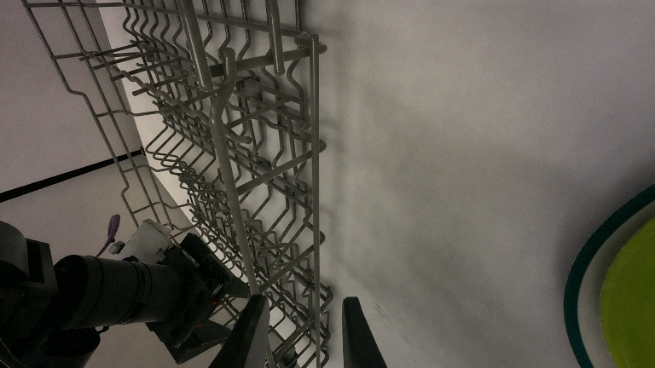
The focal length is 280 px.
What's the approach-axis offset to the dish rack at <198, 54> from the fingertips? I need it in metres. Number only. 0.020
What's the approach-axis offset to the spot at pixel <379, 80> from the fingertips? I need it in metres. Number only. 0.081
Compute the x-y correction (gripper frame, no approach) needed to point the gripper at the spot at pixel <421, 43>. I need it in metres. right: 0.054 and up: 0.109
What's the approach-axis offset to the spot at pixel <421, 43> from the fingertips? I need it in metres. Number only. 0.063
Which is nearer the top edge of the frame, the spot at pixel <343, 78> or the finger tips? The spot at pixel <343, 78>
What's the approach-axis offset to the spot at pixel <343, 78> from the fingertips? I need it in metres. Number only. 0.100
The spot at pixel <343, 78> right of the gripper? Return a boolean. True
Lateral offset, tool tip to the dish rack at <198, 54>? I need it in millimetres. left: 35
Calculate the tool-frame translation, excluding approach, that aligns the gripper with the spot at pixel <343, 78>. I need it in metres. right: 0.019 and up: 0.092
